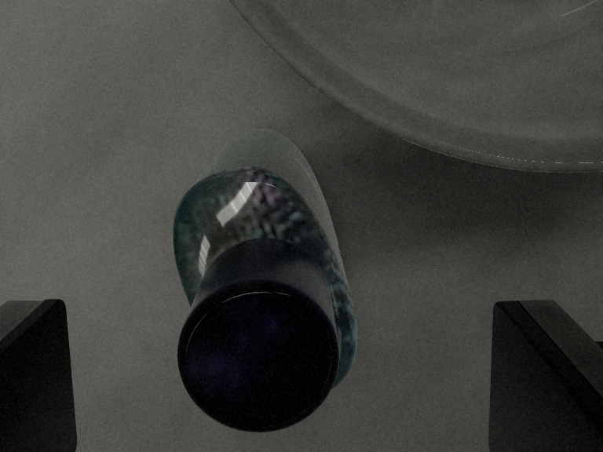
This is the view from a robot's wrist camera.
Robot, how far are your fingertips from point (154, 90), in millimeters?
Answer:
131
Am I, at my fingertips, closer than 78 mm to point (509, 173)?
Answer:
No
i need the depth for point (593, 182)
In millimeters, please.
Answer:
216
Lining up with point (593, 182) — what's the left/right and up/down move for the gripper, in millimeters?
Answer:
90 right / 2 up
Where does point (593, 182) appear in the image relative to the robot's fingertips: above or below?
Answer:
Above
